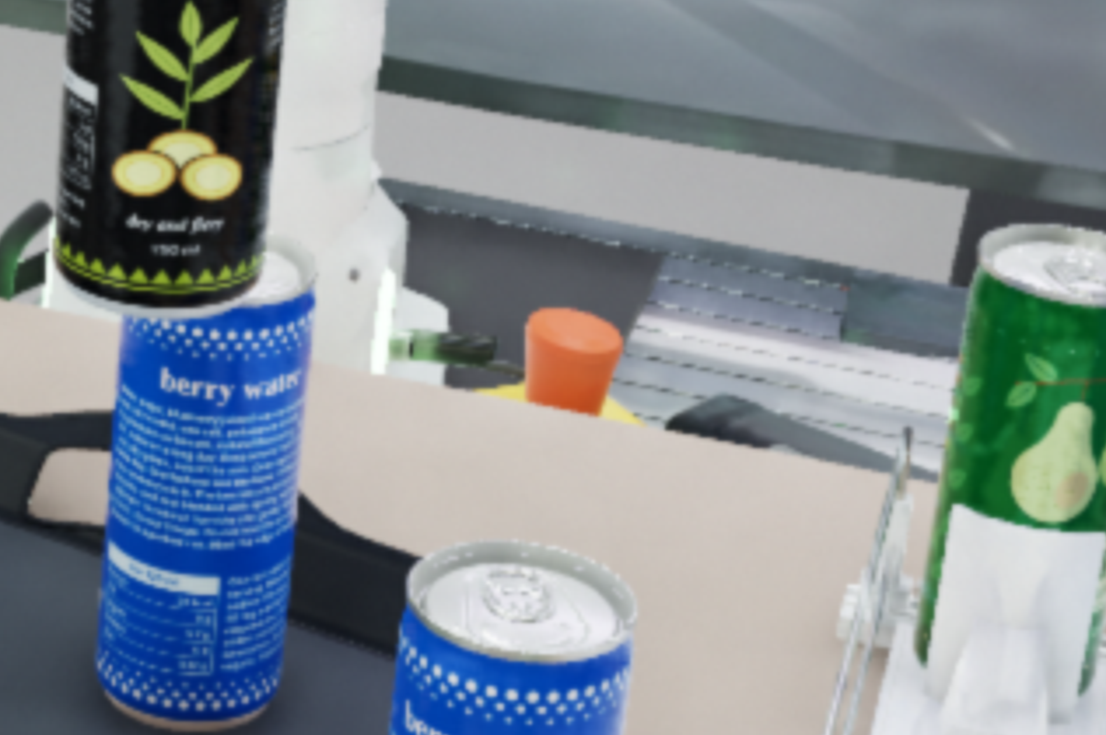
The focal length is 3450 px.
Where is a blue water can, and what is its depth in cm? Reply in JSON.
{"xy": [208, 540], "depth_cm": 92.8}
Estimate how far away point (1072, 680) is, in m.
0.97
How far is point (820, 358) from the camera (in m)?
1.56
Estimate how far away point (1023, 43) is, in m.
1.72
